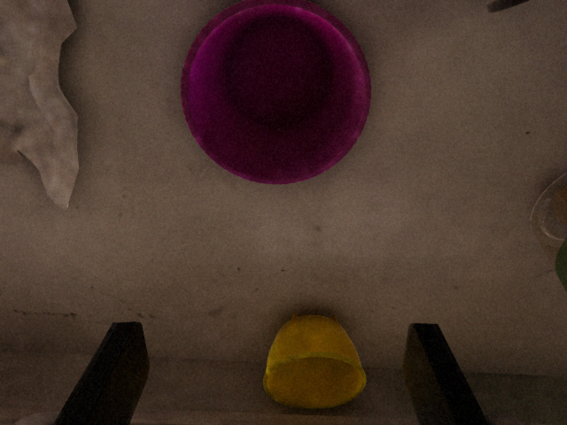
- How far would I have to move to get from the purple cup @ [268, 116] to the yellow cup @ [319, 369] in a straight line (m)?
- It's about 0.173 m.
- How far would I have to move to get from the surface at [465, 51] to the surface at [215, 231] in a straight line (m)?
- It's about 0.136 m.
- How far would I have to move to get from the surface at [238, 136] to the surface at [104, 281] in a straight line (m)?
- It's about 0.131 m.
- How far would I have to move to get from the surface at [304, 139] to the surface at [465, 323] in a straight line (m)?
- It's about 0.174 m.
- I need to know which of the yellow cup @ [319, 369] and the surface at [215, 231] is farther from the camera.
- the yellow cup @ [319, 369]
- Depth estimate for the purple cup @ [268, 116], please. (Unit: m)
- Maybe 0.152 m.
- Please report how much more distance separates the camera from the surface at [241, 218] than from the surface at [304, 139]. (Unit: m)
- That's about 0.042 m.
